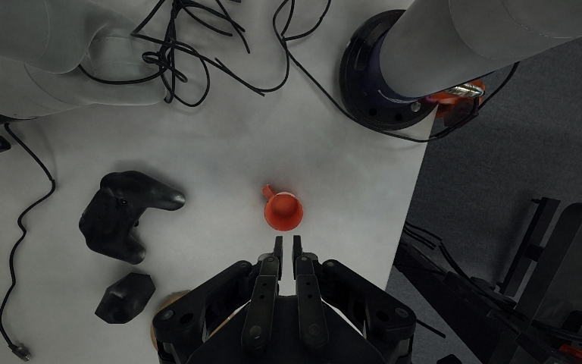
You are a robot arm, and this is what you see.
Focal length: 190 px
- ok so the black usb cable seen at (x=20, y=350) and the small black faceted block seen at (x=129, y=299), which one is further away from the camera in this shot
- The black usb cable
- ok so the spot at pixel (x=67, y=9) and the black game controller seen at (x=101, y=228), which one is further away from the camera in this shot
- The black game controller seen at (x=101, y=228)
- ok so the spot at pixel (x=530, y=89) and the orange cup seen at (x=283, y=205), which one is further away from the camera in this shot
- The spot at pixel (x=530, y=89)
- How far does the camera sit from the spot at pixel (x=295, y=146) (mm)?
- 300 mm
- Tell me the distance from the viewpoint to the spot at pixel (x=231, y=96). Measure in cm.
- 28.8 cm
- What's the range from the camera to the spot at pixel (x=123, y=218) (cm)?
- 27.6 cm
